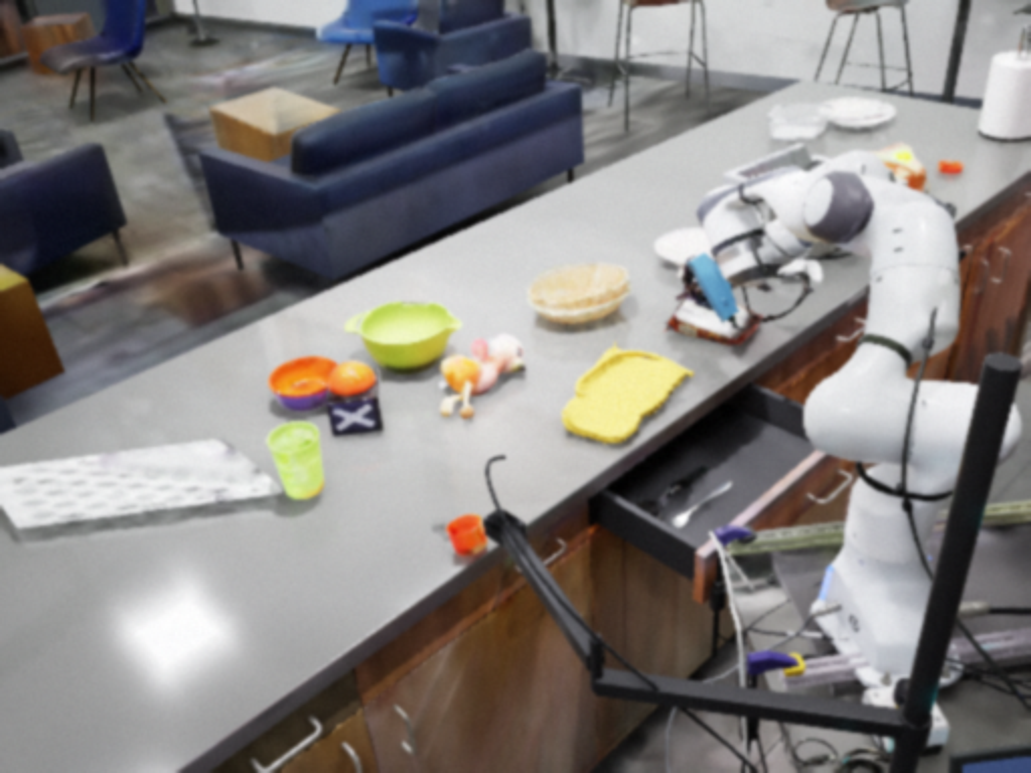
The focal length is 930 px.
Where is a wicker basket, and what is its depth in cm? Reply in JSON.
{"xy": [554, 290], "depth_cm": 212.1}
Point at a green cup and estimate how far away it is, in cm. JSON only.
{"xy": [301, 453], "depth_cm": 155.0}
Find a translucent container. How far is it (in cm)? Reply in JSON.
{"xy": [792, 119], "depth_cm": 284.9}
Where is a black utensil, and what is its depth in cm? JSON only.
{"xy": [695, 476], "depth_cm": 177.3}
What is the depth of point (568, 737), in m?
1.93
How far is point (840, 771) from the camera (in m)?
1.17
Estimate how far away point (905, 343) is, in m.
1.17
